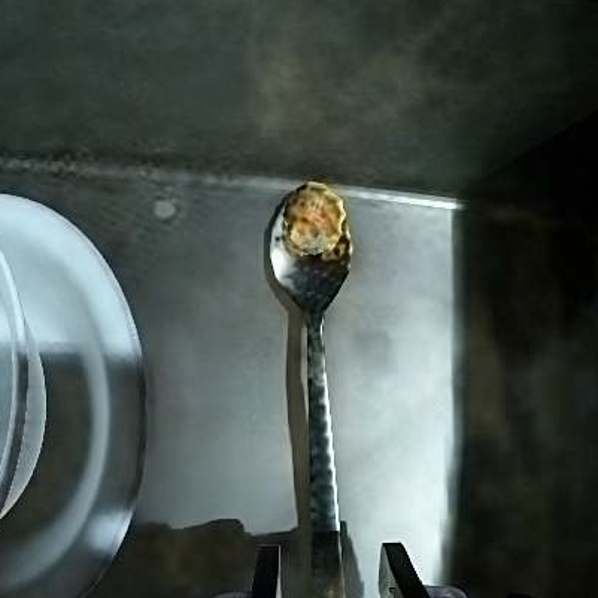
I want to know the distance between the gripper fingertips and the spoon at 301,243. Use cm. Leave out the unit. 12.9
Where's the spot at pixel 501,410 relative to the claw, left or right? right
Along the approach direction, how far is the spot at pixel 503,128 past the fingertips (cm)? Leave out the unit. 2.9
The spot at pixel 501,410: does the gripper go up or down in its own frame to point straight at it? up
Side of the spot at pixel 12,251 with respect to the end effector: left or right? left
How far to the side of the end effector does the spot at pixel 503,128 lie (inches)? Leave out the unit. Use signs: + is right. +3.0
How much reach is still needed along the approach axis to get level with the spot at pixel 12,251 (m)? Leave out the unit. 0.031
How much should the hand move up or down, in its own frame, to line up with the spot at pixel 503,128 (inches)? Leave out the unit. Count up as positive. +6.4
